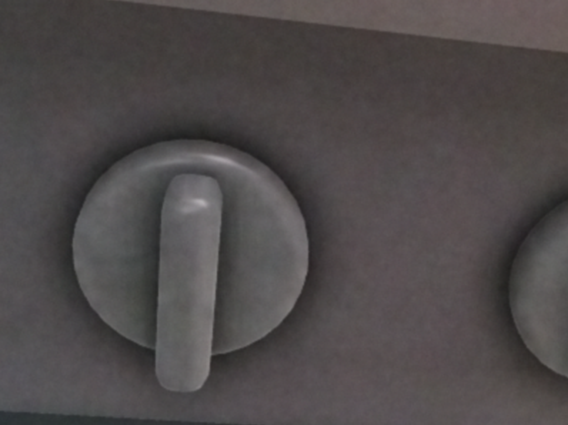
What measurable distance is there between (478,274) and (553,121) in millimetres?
29

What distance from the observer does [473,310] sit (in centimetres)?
16.1

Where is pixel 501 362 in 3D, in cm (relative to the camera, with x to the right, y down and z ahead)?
(4.0, 2.7, 16.6)

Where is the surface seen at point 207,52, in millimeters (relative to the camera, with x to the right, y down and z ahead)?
(-11, -23, 140)

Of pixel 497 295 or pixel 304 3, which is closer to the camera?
pixel 304 3

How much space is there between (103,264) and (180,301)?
1.8cm

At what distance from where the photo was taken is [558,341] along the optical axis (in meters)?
0.15

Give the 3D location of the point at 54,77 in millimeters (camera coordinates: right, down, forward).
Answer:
(-33, -20, 142)

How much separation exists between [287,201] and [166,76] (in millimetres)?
26

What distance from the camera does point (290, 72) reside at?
141mm

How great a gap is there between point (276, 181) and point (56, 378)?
56 millimetres

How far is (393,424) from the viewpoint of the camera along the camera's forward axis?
172mm

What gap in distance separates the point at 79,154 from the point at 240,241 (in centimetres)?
2.8

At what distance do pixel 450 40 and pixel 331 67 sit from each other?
0.71 inches

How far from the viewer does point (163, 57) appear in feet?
0.46

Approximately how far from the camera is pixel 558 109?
0.14 m

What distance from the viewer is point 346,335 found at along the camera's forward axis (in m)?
0.16

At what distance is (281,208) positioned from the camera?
5.58 inches

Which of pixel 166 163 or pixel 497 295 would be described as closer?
pixel 166 163

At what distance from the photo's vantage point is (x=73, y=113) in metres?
0.14
